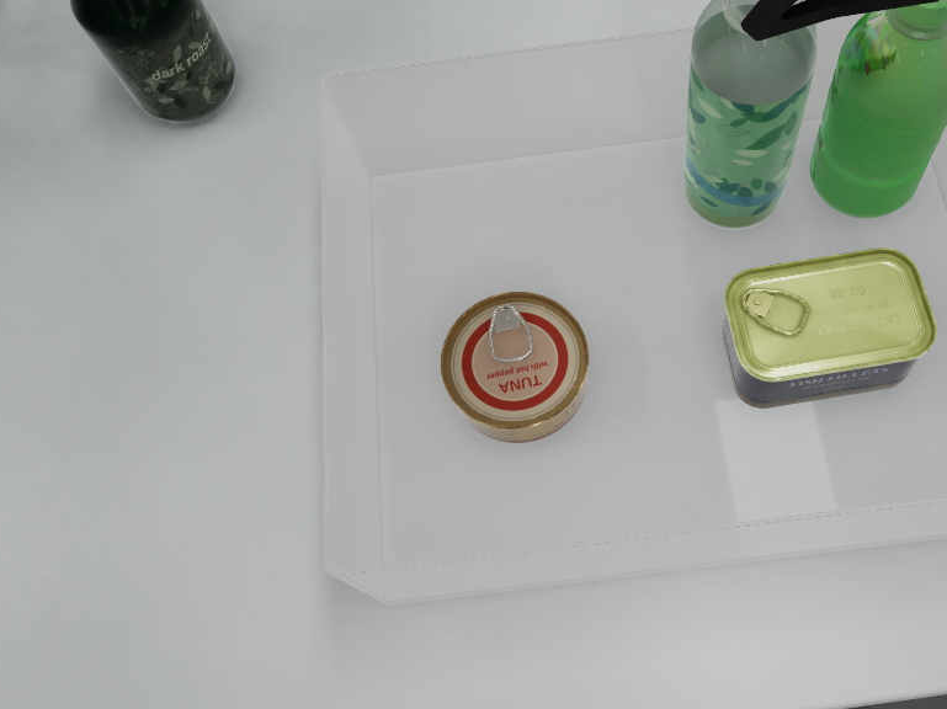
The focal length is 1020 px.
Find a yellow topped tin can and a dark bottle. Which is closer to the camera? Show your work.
Yellow topped tin can: at (872, 308), depth ~ 50.1 cm
Dark bottle: at (150, 31), depth ~ 55.7 cm
Comparison: 50.1 < 55.7
Closer to the camera: yellow topped tin can
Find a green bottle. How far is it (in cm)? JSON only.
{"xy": [862, 172], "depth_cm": 52.9}
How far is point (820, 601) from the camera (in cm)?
49.0
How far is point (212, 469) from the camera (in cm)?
53.9
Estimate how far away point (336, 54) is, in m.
0.65
